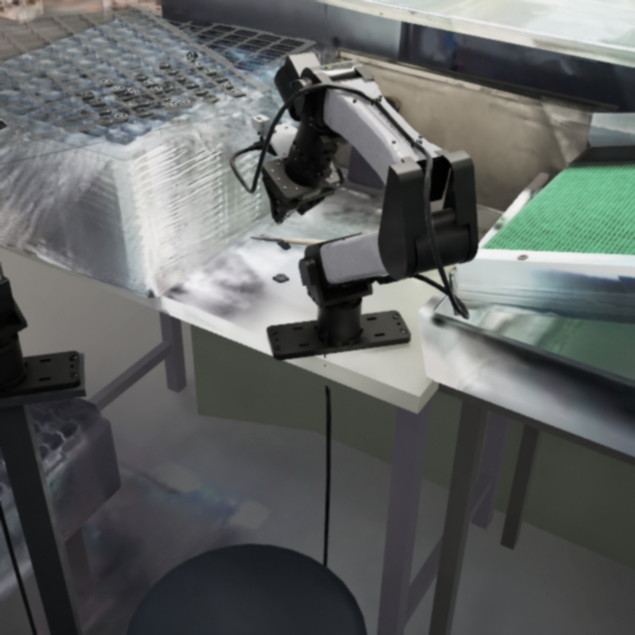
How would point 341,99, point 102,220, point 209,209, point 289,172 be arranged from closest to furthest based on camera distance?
point 341,99 < point 289,172 < point 102,220 < point 209,209

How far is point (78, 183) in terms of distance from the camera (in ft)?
4.207

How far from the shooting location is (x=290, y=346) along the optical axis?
1221 millimetres

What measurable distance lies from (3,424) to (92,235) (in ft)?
1.035

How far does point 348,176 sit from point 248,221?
0.833ft

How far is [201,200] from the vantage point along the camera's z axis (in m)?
1.377

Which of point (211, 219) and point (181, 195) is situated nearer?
point (181, 195)

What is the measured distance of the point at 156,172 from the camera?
126.1 centimetres

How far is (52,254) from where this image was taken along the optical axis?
140.1 cm

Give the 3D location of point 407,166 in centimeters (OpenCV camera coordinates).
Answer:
(9.2, -15.6, 90.4)

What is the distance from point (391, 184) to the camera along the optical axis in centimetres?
90.9

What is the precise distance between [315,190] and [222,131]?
0.258 meters

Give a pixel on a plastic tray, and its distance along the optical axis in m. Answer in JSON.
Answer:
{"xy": [45, 118], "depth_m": 1.210}

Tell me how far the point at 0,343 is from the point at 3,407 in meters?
0.088

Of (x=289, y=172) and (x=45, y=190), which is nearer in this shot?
(x=289, y=172)

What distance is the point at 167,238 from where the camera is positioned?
1324 mm

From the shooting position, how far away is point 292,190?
1181 millimetres

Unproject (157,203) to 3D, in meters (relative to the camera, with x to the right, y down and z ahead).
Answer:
(-0.234, -0.166, 1.282)
